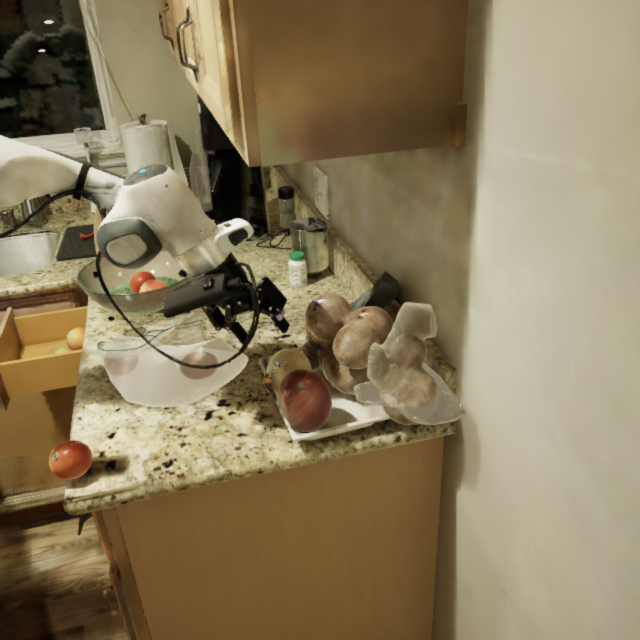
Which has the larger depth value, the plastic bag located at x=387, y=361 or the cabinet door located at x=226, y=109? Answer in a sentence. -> In terms of distance to the camera, between the plastic bag located at x=387, y=361 and the cabinet door located at x=226, y=109 the larger belongs to the plastic bag.
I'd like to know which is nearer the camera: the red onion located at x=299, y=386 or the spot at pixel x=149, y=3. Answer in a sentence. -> Between the spot at pixel x=149, y=3 and the red onion located at x=299, y=386, the nearer to the camera turns out to be the red onion located at x=299, y=386.
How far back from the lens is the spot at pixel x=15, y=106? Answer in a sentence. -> Looking through the camera, the spot at pixel x=15, y=106 is about 213 centimetres away.
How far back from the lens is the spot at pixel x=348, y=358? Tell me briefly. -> The depth of the spot at pixel x=348, y=358 is 105 centimetres.
